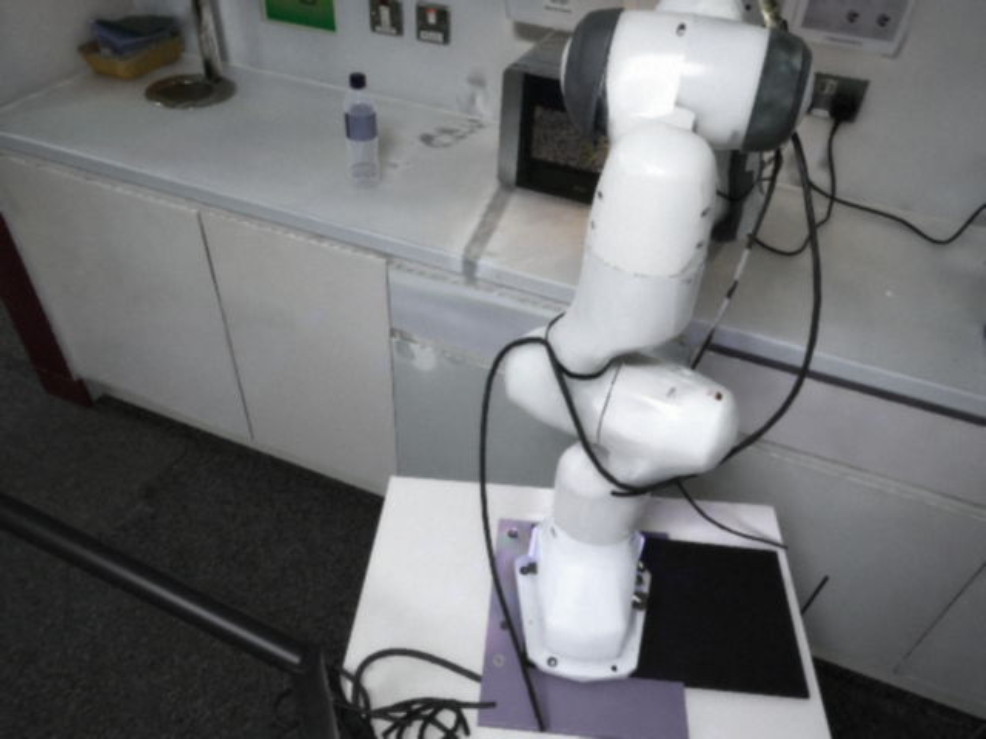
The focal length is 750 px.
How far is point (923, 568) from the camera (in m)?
1.41
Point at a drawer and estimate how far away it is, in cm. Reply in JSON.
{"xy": [458, 327], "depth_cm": 148.6}
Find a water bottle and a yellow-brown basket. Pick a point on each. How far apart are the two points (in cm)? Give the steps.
Water bottle: at (356, 105), depth: about 143.3 cm
Yellow-brown basket: at (105, 63), depth: about 187.3 cm
Difference across the image: about 75.7 cm
Depth difference = 187.3 - 143.3 = 44.0 cm
Distance = sqrt(difference across the image^2 + depth difference^2) = sqrt(75.7^2 + 44.0^2) = 87.6 cm
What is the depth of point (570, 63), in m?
0.65
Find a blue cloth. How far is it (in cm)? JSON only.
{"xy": [116, 45], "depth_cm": 187.7}
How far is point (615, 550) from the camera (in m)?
0.91
